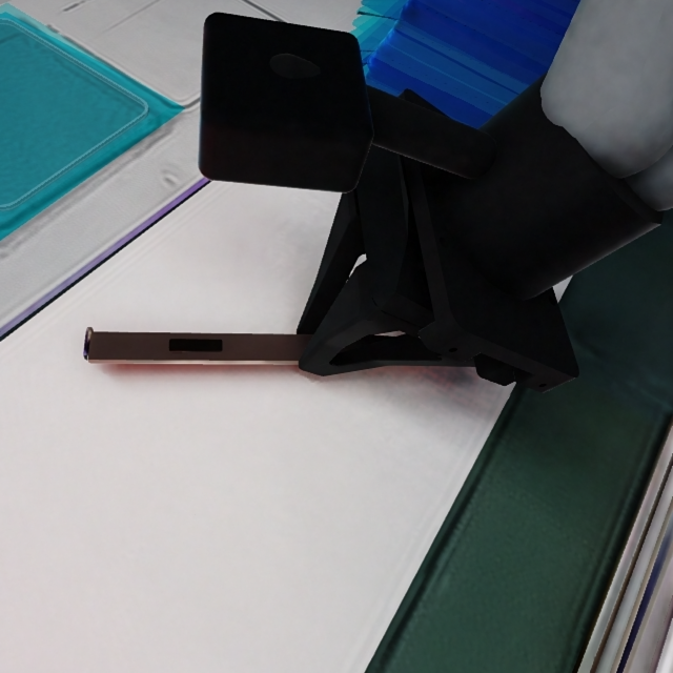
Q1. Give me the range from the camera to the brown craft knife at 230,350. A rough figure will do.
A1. 27 centimeters

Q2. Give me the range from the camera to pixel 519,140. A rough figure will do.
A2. 18 centimeters

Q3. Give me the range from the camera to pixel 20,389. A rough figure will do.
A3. 26 centimeters

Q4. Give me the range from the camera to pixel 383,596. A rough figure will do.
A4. 24 centimeters

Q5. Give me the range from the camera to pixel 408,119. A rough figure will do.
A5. 17 centimeters

